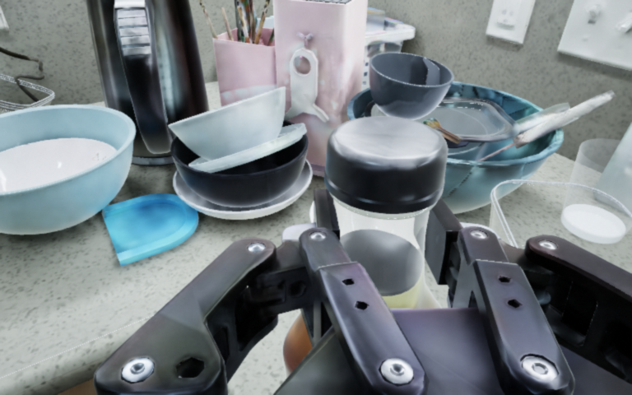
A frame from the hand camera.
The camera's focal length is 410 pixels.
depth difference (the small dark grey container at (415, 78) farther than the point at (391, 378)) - 50.3 centimetres
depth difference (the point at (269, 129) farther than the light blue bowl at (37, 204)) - 7.7 centimetres
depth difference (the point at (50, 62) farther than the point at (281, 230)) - 24.1 centimetres
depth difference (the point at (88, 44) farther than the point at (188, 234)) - 27.7 centimetres
